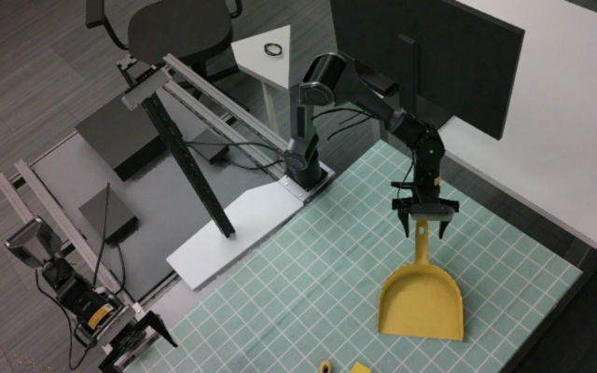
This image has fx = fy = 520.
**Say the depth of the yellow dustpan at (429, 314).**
1.16 m.

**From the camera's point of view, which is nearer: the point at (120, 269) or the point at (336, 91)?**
The point at (336, 91).

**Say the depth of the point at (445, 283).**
1.19 m.

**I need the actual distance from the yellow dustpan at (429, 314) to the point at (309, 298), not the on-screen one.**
0.28 m.

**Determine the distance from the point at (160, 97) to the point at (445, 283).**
1.11 m.

